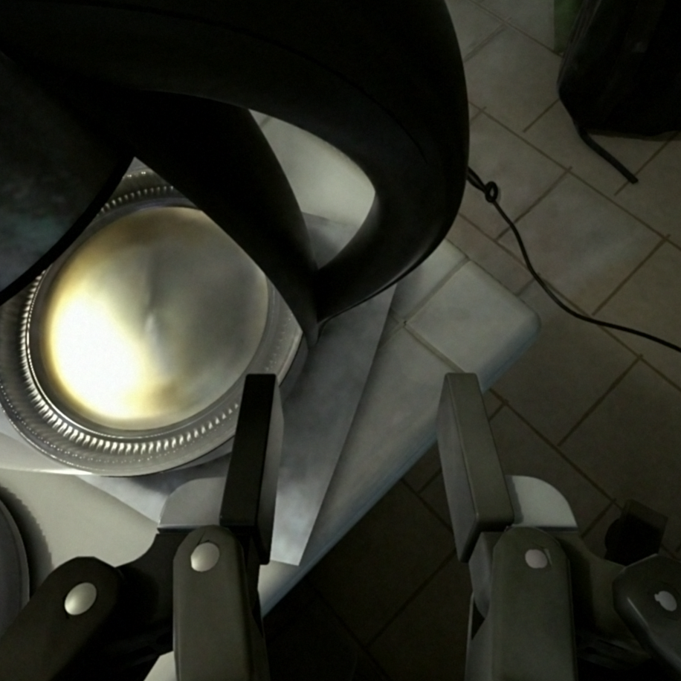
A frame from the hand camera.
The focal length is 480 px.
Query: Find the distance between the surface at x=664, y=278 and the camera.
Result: 121.0 centimetres.
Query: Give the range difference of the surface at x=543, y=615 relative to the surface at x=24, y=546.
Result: -17.0 centimetres.
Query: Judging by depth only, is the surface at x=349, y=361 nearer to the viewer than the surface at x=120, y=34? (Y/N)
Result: N.
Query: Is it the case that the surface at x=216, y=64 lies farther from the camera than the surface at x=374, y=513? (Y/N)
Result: N.
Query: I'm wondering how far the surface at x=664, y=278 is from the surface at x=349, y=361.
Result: 126.3 centimetres.
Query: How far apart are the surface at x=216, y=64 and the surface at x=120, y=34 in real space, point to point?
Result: 1.4 centimetres.
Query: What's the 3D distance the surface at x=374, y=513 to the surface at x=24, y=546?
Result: 94.4 centimetres.
